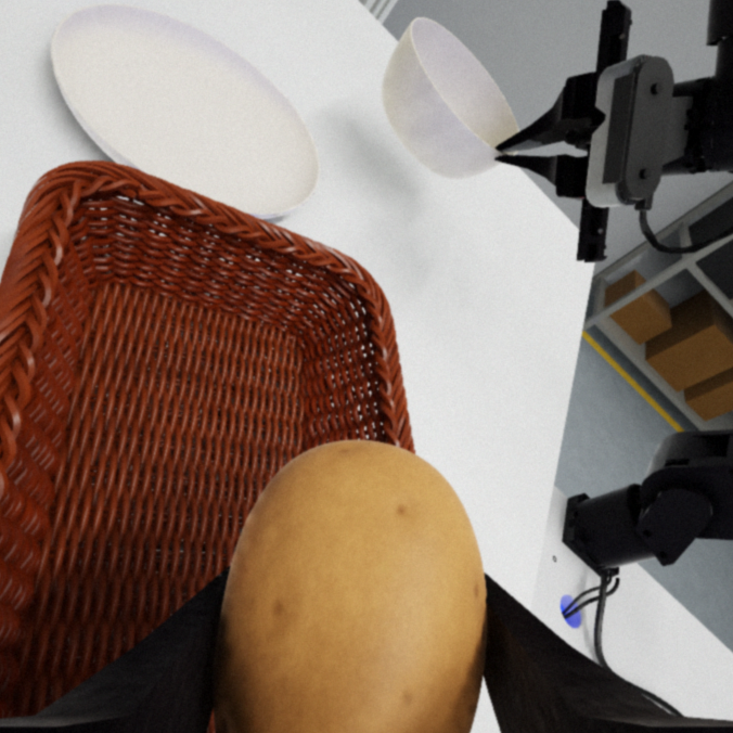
Between the beige bowl at (446, 115) and the beige plate at (139, 81), the distance is 0.24 m.
Measured from the camera, the closer of the spot at (666, 68) and the spot at (55, 385) is the spot at (55, 385).
The depth of the spot at (601, 157) minus the depth of the spot at (136, 612) comes out to 0.10 m.
In this image, the depth of the beige plate at (139, 81) is roughly 0.41 m.
The estimated depth of the spot at (48, 683) from the camera is 0.20 m.
